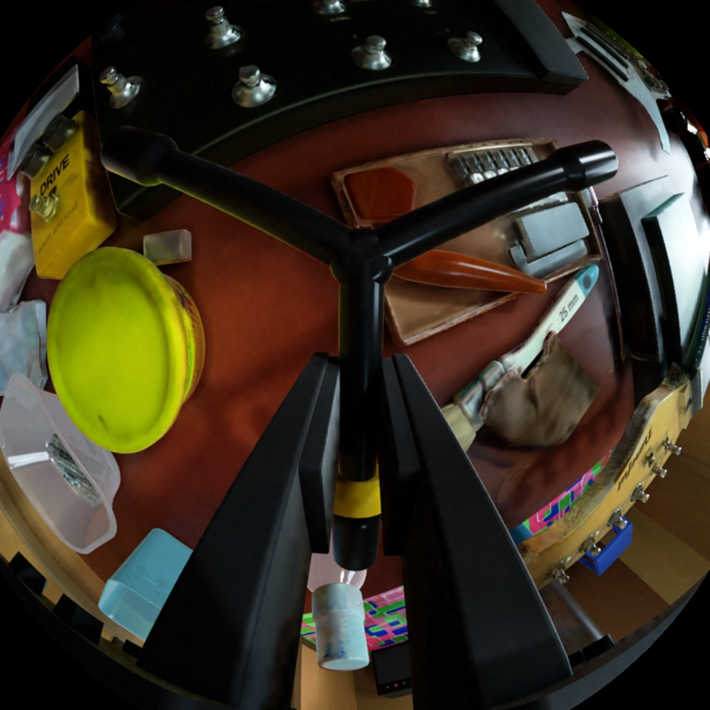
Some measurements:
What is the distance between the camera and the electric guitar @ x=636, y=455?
0.10 metres
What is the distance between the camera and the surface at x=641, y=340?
0.15 metres
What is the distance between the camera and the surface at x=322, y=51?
0.09 metres
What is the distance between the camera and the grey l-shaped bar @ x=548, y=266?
0.14 metres
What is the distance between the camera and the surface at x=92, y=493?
0.14 metres
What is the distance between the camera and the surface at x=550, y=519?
1.24 metres
